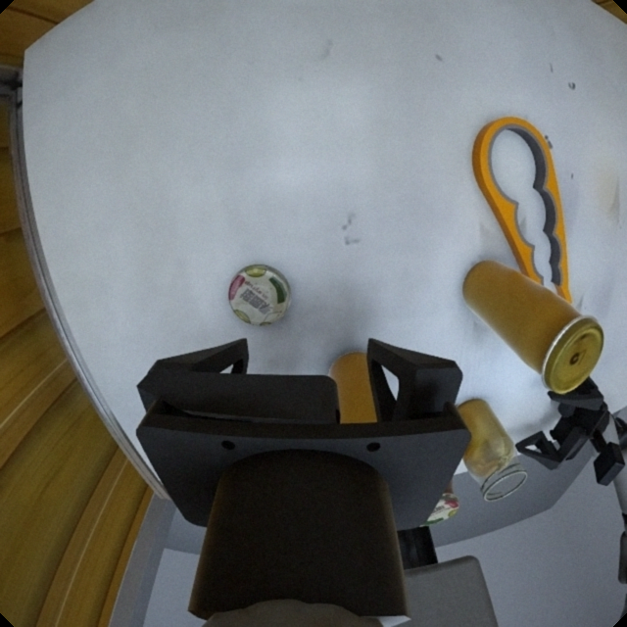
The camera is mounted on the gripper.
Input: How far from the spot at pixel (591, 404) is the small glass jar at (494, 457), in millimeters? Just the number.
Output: 156
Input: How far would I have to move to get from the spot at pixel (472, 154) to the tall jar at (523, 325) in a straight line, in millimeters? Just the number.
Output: 156
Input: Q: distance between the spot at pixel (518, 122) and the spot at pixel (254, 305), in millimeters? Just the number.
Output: 301
